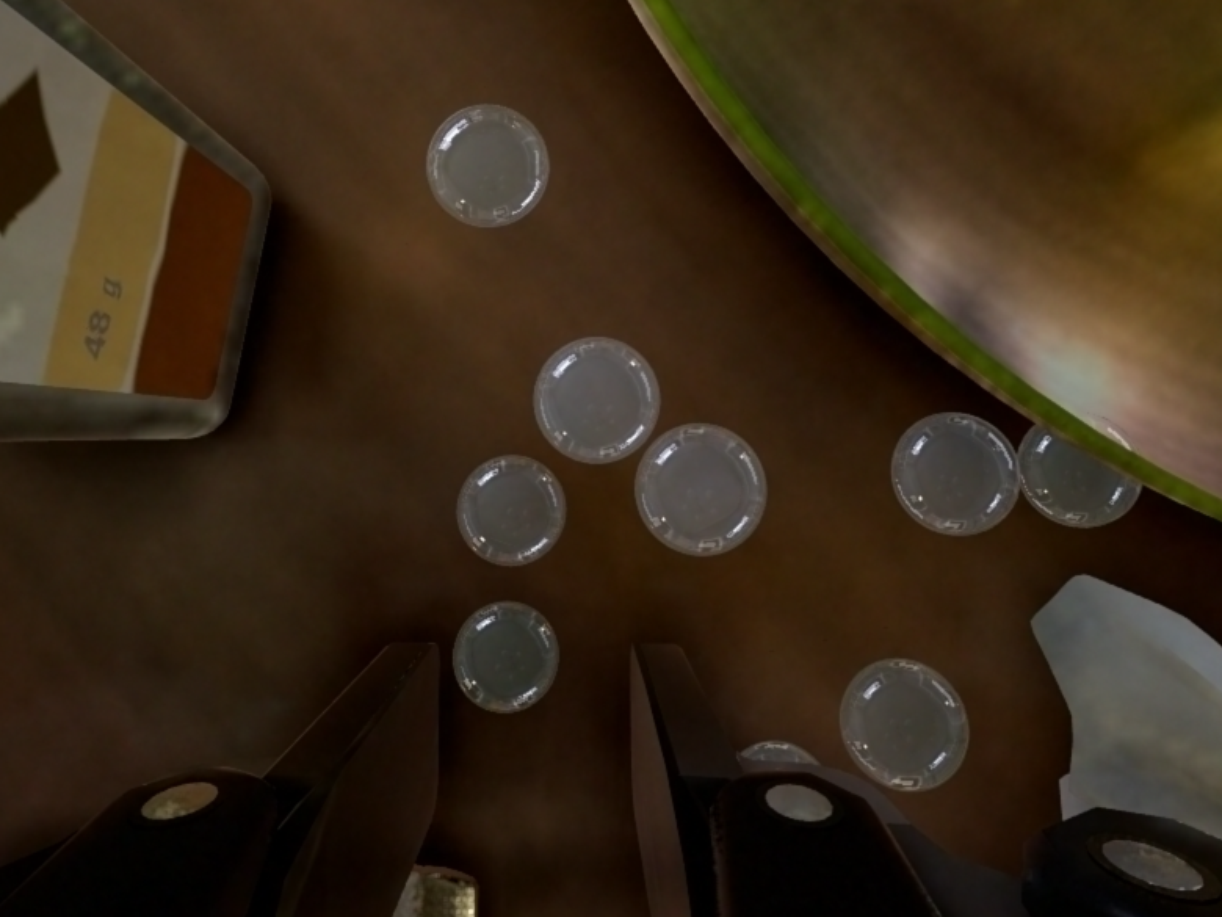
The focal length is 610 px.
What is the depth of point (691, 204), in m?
0.098
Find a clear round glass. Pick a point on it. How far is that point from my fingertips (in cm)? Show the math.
Where the fingertips would meet: at (534, 719), depth ≈ 8.5 cm
Clear round glass: at (514, 659), depth ≈ 8.4 cm
Ahead = object depth − fingertip depth = 8.4 − 8.5 = -0.1 cm
Right of the fingertips ≈ -0.3 cm
Down from the fingertips ≈ -0.9 cm
Straight-line distance = √(ahead² + right² + down²) = √((-0.1)² + (-0.3)² + (-0.9)²) = 1.0 cm
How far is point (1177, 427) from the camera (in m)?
0.092
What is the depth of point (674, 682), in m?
0.069
